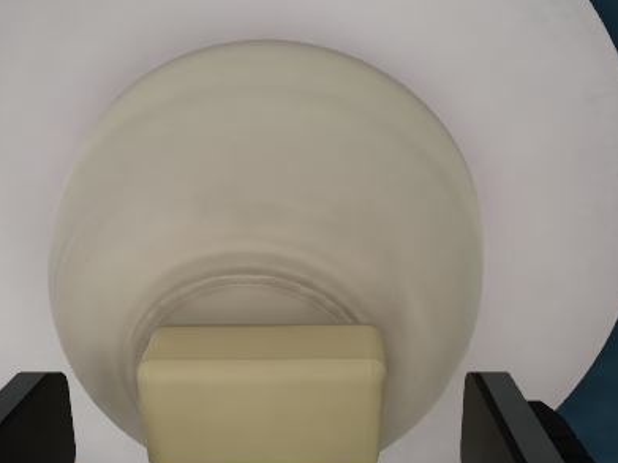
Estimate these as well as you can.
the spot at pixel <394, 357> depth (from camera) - 5in.
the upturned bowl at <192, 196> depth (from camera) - 4in.
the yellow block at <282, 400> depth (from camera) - 4in.
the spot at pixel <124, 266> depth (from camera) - 5in.
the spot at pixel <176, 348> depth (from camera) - 4in.
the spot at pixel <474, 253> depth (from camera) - 5in.
